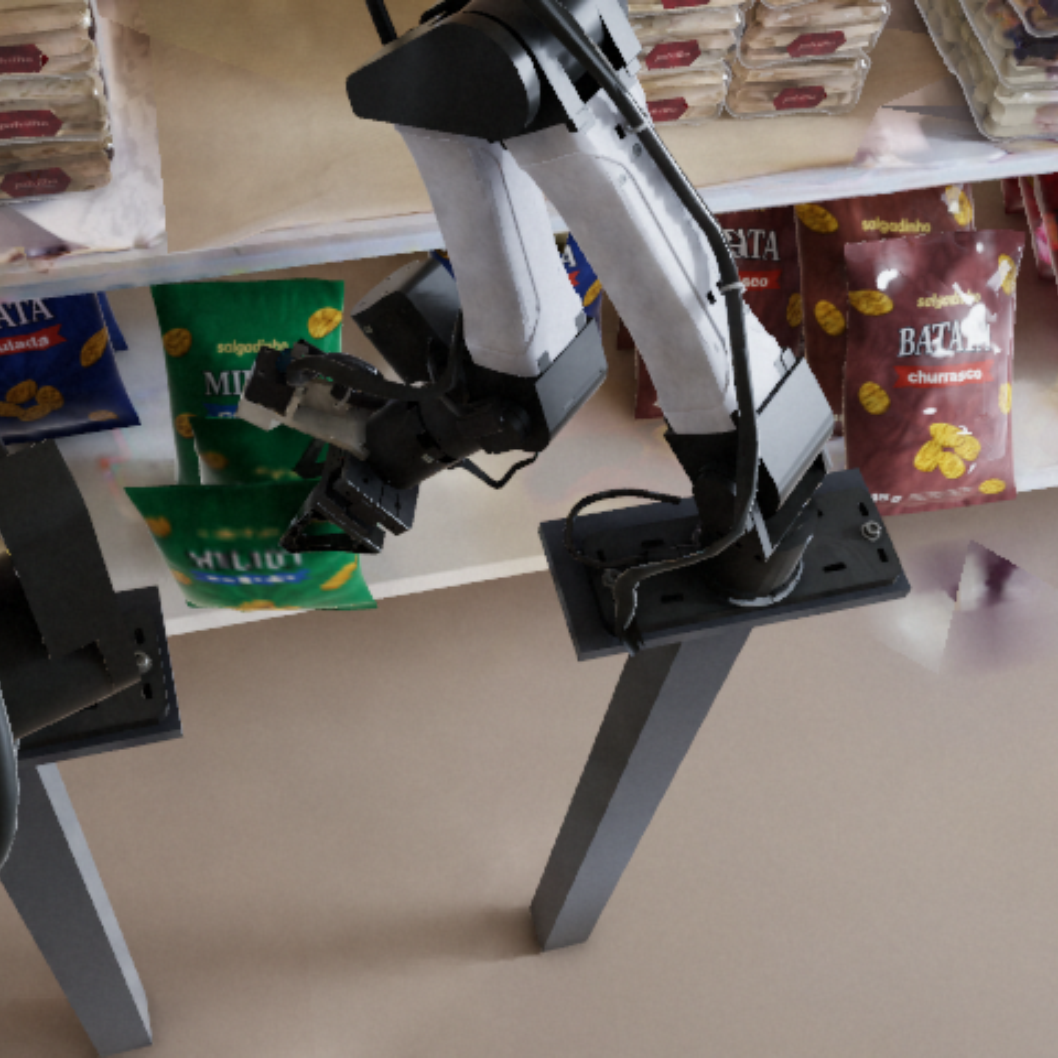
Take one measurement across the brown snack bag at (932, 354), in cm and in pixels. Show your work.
Physical size ≈ 27.3 cm
Endpoints: (930, 511), (934, 233)
Apparent size = √((934 - 930)² + (511 - 233)²) = 278 px
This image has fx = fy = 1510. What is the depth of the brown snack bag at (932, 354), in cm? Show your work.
Distance from the camera = focal length · physical size / apparent size = 1510 · 27.3 / 278 = 148.3 cm
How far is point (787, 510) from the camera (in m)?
0.89
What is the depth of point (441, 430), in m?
0.99
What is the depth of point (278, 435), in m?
1.14
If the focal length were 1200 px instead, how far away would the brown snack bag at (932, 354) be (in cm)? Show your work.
Distance from the camera = focal length · physical size / apparent size = 1200 · 27.3 / 278 = 117.8 cm
